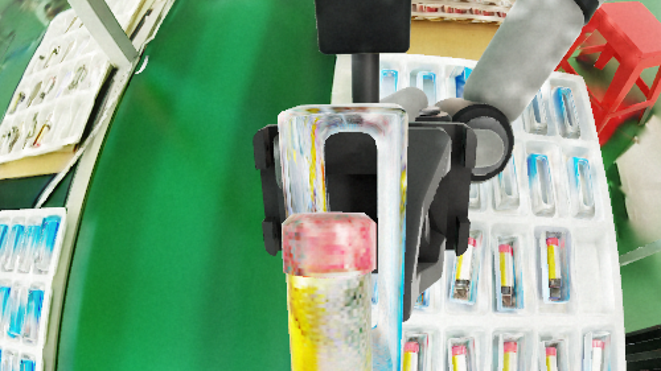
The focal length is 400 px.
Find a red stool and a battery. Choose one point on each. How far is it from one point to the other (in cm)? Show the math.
Red stool: at (640, 41), depth ≈ 103.0 cm
Battery: at (328, 369), depth ≈ 6.6 cm
Difference in the image plane ≈ 111.5 cm
Depth difference = 103.0 - 6.6 = 96.4 cm
Total distance = sqrt(difference in the image plane^2 + depth difference^2) = sqrt(111.5^2 + 96.4^2) = 147.4 cm
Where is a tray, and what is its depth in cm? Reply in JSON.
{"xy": [35, 127], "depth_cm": 56.2}
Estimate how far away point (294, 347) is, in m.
0.069
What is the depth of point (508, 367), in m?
0.380
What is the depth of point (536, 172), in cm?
44.3
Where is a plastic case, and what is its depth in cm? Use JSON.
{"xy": [303, 192], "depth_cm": 9.7}
